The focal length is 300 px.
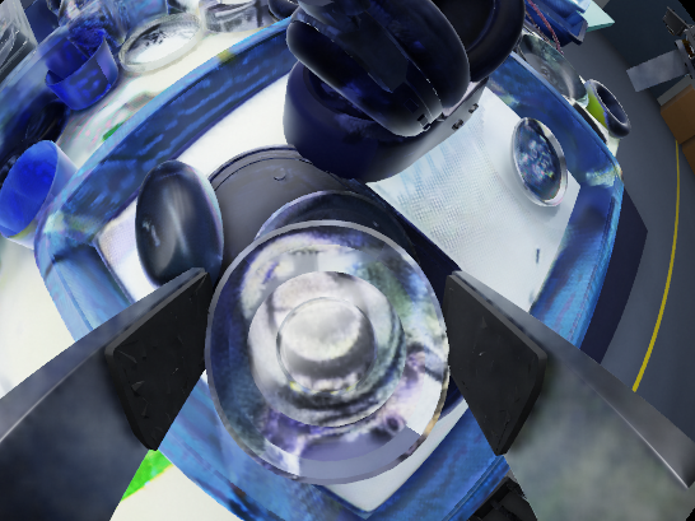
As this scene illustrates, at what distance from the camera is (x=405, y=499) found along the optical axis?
4.62 inches

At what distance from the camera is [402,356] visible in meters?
0.07

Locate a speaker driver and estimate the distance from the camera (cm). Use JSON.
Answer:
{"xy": [368, 370], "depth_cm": 6.6}

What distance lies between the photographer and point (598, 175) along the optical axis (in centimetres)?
18.1

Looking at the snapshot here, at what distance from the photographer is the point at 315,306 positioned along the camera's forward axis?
0.07 m

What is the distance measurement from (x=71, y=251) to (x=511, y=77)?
33.0 centimetres

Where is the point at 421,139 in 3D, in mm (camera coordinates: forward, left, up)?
(134, -37, 60)

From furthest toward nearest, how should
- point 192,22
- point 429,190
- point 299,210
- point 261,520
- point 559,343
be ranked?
1. point 192,22
2. point 429,190
3. point 299,210
4. point 261,520
5. point 559,343

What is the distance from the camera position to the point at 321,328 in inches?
2.67

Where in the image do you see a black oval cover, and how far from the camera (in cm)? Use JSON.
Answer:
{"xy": [176, 228], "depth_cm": 11.4}

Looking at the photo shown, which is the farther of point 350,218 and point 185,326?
point 350,218

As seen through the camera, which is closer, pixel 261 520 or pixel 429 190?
pixel 261 520

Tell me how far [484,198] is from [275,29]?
17.0 centimetres

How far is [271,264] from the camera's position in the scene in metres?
0.09

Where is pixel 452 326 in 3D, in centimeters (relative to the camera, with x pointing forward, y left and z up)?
(7.2, -2.7, -1.7)

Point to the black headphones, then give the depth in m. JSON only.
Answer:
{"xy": [420, 28], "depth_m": 0.070}

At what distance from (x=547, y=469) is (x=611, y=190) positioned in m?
0.23

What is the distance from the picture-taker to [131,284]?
0.13 m

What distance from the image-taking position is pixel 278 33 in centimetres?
14.1

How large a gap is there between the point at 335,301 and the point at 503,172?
17.1 centimetres
